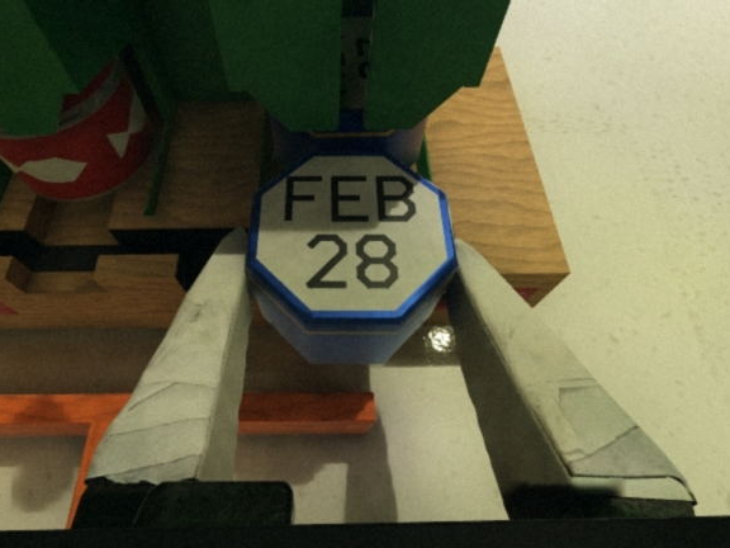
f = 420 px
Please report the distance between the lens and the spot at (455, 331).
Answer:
114 mm
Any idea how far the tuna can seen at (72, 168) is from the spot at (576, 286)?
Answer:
215 mm
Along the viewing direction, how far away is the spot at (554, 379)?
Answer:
82 mm
